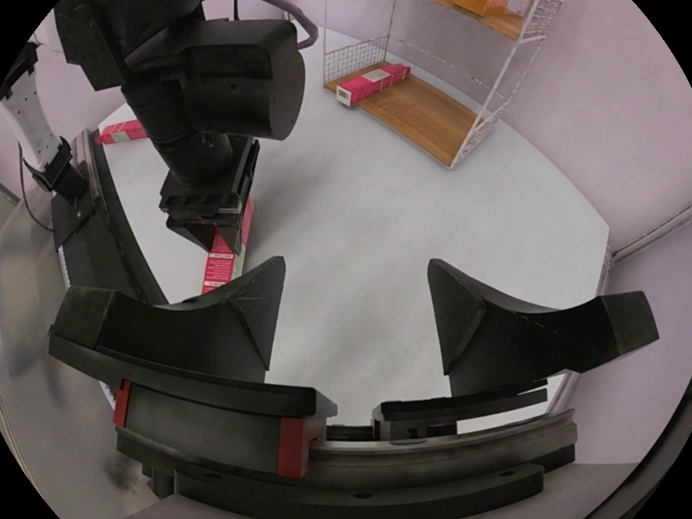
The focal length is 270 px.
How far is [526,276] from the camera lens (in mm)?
336

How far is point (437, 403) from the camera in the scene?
69 mm

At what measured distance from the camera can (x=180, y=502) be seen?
0.057 feet

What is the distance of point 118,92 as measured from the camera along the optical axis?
1.457ft

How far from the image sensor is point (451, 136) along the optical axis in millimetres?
408

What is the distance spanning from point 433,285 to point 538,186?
44.6 centimetres

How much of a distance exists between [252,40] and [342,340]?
28.4 cm

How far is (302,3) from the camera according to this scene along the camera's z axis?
0.562 metres

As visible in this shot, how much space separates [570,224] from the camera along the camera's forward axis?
38.2 cm

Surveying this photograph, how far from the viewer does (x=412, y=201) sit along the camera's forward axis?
36.7cm

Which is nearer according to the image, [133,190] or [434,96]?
[133,190]

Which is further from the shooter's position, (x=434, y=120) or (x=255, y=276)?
(x=434, y=120)

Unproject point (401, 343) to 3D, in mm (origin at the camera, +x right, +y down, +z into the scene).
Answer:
(64, 98, 295)

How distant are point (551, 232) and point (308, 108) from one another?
491 millimetres

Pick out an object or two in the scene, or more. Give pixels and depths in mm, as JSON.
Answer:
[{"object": "pink toothpaste box", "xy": [118, 130], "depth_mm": 373}]

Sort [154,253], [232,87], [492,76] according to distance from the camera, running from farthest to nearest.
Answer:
[492,76] > [154,253] > [232,87]

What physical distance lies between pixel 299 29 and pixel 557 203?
33.08 inches

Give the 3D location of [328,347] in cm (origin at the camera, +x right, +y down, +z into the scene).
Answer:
(-1.9, 9.9, 28.9)
